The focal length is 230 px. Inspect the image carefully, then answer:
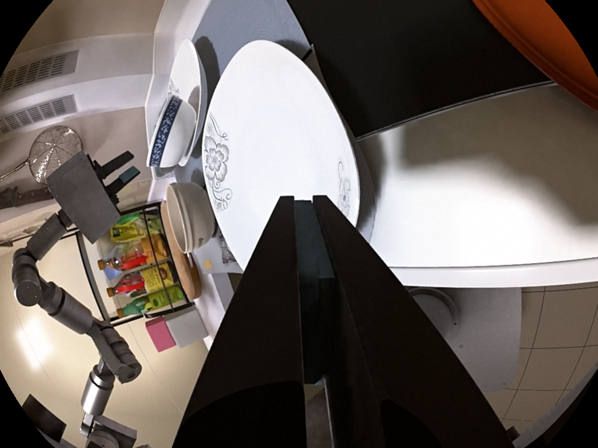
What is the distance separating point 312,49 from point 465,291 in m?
0.579

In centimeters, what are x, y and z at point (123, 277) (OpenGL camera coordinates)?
(-65.6, -20.2, -66.6)

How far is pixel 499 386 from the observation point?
1.177 ft

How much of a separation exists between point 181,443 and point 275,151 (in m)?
0.201

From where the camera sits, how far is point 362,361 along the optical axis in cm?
1.7

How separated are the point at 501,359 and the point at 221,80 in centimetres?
81.8

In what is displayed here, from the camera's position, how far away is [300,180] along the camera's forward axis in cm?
17.9

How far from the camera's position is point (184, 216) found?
31.1 cm

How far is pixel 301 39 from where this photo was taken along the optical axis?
140 mm

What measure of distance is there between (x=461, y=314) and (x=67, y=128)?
1.103 m

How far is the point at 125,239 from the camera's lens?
675mm

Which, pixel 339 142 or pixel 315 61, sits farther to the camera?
pixel 315 61

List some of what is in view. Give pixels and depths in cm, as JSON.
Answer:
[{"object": "green bottle", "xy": [135, 308], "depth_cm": 66.6}, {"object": "cooking oil bottle", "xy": [120, 262], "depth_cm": 64.2}, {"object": "cream bowl", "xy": [191, 227], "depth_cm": 32.1}]

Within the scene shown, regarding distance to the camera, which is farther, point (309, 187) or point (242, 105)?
point (242, 105)

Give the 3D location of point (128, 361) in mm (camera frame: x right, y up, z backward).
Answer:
(-334, -271, -304)

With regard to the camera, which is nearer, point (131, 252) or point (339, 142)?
point (339, 142)

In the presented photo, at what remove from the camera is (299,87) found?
13.4cm

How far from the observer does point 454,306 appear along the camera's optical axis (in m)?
0.458
